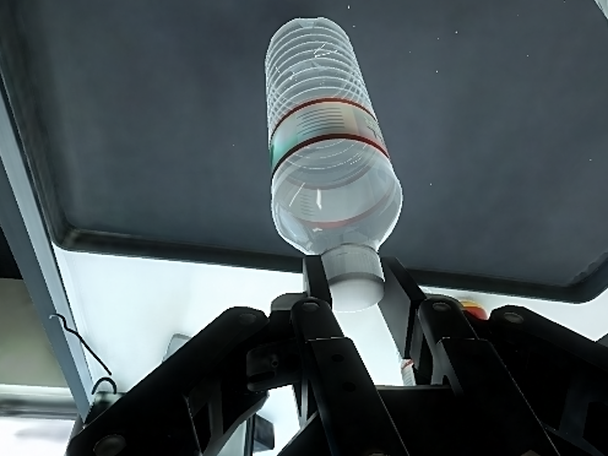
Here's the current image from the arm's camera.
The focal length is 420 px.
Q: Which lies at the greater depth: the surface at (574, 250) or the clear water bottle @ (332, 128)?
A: the surface at (574, 250)
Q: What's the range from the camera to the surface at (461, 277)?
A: approx. 51.3 centimeters
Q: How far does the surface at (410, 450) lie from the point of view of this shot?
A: approx. 8.1 centimeters
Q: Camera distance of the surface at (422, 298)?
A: approx. 13.5 centimeters
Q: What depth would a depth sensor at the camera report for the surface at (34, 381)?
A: approx. 149.2 centimeters
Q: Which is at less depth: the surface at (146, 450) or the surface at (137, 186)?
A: the surface at (146, 450)
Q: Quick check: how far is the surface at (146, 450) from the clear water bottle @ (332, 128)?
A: approx. 14.3 centimeters
